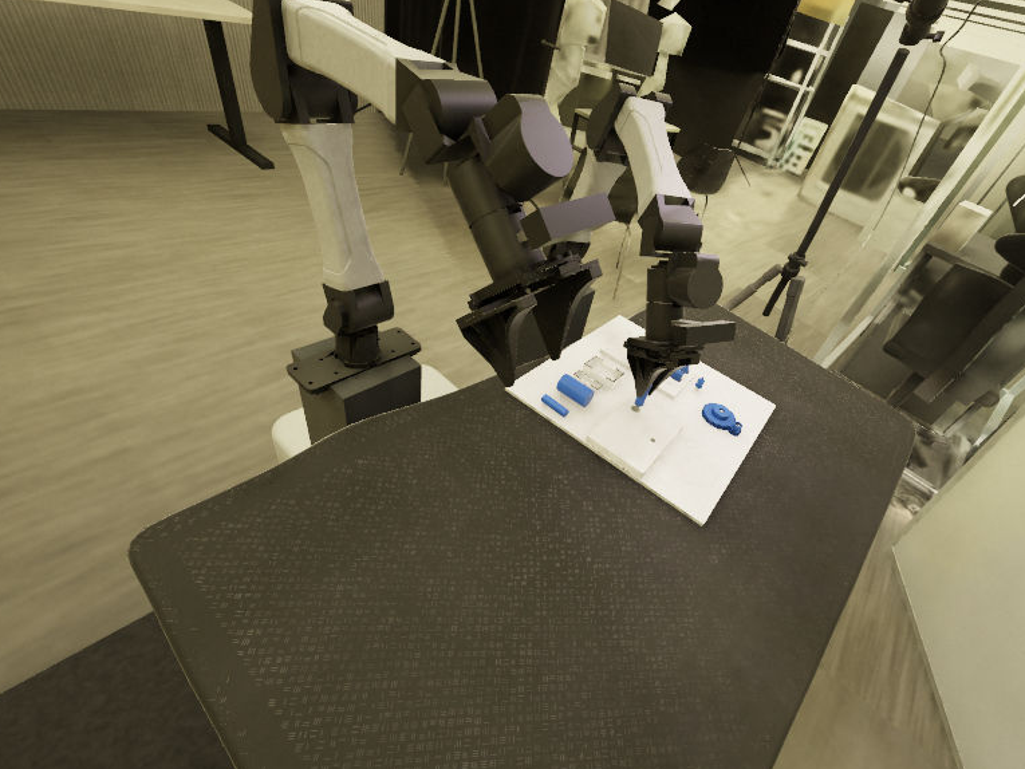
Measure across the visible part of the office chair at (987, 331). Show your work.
Actual span ≈ 42.5 cm
Endpoints: (938, 281), (1019, 364)
Apparent span = √((1019 - 938)² + (364 - 281)²) = 116 px
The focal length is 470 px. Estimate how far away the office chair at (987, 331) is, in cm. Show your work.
Distance from the camera = focal length · actual span / apparent span = 470 · 42.5 / 116 = 172.2 cm
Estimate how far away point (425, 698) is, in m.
0.46
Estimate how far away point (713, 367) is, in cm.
100.6
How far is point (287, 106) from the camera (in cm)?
52.2
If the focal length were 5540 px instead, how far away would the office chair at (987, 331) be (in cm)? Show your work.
Distance from the camera = focal length · actual span / apparent span = 5540 · 42.5 / 116 = 2029.7 cm
